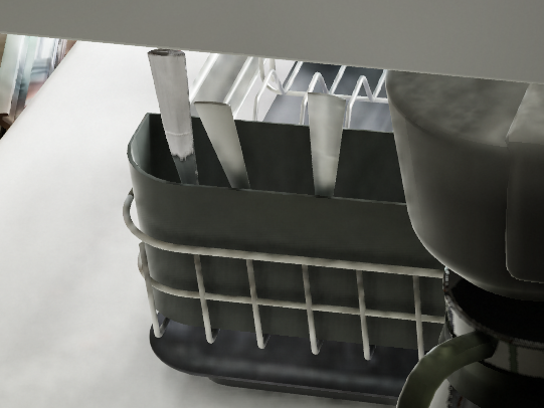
> Are the camera and point column 358, row 113 separated by more than 360 centimeters?
A) Yes B) No
B)
> Estimate the distance from the camera to the dish rack at pixel column 148, row 240.
A) 116.3 centimeters B) 77.8 centimeters C) 259.5 centimeters D) 173.7 centimeters
A)
> Estimate the distance from the camera to the silver utensil at pixel column 178, row 97.
A) 227.8 centimeters B) 53.2 centimeters C) 110.1 centimeters
C)
> farther from camera: point column 26, row 84 or point column 154, row 237?
A) point column 26, row 84 B) point column 154, row 237
A)
